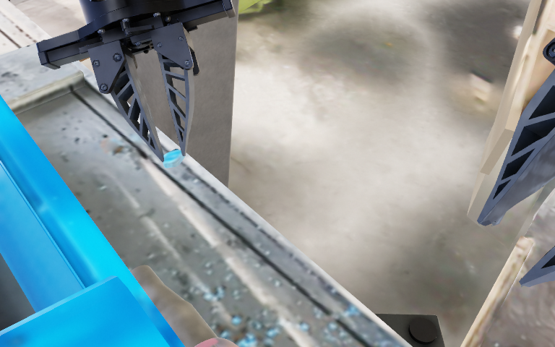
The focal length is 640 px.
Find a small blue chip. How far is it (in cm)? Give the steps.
Position in the image: (170, 162)
Edge pixels: (163, 163), (182, 154)
Apparent span = √((182 - 163)² + (163 - 154)²) = 21 px
True span ≈ 1.5 cm
Distance = focal length · true span / apparent span = 640 · 1.5 / 21 = 45.7 cm
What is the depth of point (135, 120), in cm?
46.5
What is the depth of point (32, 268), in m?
0.36
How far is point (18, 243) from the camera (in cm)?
37.2
